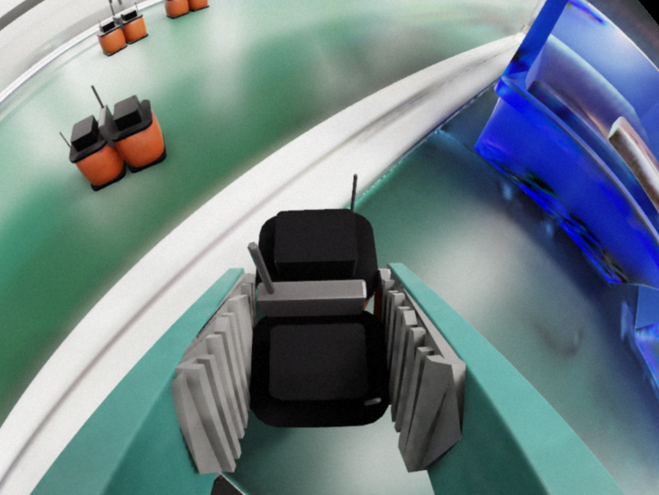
Question: In 3D, how far are the fingertips from the orange twin cylinders at pixel column 112, row 31? (Unit: cm)
Answer: 35.4 cm.

